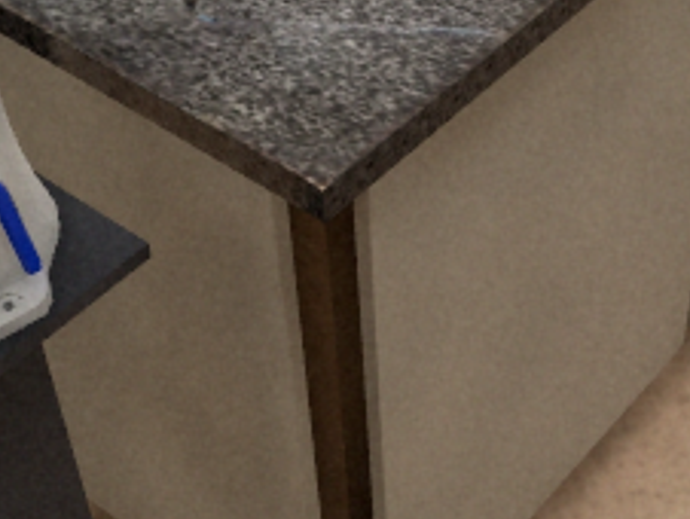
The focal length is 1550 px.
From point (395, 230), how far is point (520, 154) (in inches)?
6.67

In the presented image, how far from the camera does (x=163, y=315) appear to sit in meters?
1.399

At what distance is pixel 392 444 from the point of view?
1385 mm

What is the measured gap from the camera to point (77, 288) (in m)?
0.920

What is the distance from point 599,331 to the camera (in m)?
1.672

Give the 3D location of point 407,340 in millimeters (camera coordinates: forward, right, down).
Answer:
(1312, 53, 68)

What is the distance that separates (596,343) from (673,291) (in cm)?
17.6

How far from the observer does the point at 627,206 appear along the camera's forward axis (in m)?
1.565

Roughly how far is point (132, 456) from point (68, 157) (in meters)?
0.431

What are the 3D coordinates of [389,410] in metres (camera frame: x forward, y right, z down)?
(1.348, 0.039, 0.130)

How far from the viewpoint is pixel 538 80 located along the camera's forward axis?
4.192 ft

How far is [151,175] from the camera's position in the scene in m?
1.257

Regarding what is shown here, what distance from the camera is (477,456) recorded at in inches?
61.39

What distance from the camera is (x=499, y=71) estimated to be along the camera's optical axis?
1.100 m

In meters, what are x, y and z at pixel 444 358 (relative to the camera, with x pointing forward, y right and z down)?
(1.387, 0.088, 0.088)
